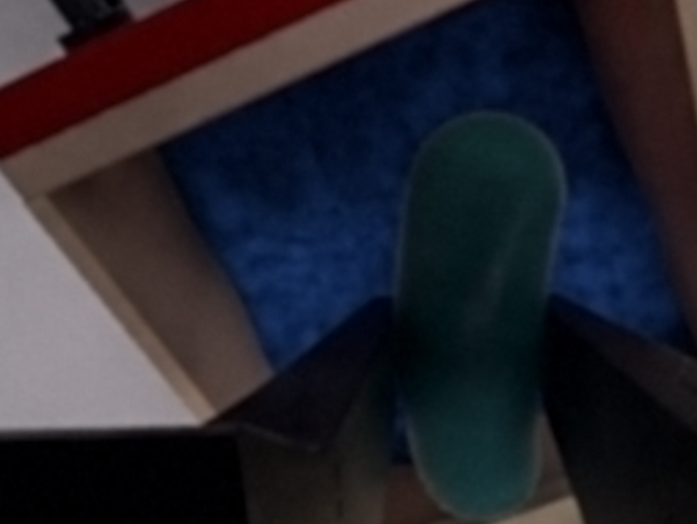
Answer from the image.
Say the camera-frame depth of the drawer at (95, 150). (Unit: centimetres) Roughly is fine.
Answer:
About 9 cm.
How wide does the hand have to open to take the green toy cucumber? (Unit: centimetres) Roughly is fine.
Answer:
About 2 cm.
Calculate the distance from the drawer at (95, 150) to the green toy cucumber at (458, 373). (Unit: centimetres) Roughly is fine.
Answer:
About 6 cm.
